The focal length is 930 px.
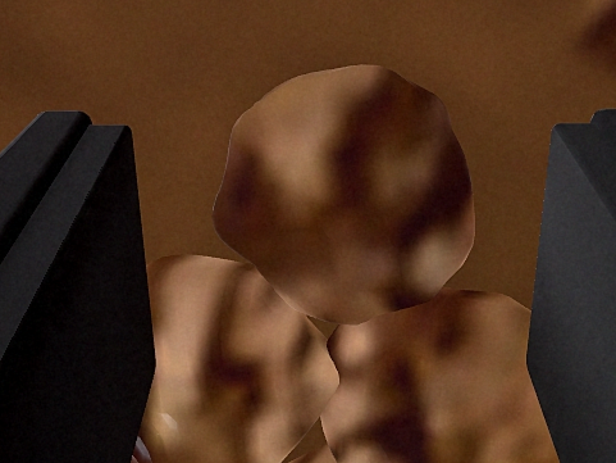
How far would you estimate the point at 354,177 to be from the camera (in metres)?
0.100

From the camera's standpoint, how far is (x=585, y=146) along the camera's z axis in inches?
2.56

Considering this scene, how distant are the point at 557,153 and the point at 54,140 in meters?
0.036

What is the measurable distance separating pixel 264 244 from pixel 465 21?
0.033 meters

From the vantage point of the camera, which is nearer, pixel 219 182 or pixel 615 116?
pixel 615 116

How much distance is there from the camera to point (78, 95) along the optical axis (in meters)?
0.103

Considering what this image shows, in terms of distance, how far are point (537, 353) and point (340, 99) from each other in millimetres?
36

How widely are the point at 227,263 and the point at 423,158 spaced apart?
2.6cm

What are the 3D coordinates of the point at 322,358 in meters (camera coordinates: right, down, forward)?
(0.002, 0.015, 0.108)

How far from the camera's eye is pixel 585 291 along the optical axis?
0.201ft

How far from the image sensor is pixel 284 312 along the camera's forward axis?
10.7cm

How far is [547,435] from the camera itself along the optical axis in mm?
108

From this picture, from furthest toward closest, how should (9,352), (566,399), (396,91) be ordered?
(396,91)
(566,399)
(9,352)

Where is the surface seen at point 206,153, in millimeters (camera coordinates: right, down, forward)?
(-11, -9, 106)

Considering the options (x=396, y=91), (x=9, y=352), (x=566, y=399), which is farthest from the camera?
(x=396, y=91)

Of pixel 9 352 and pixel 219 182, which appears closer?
pixel 9 352

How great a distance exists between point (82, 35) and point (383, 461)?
0.060 metres

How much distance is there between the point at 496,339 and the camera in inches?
4.18

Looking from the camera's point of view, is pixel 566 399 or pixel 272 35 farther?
pixel 272 35

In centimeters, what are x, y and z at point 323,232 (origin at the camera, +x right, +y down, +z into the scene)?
(0.2, 0.0, 10.3)

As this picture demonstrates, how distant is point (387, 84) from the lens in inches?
3.86

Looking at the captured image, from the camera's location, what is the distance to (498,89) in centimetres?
10.5
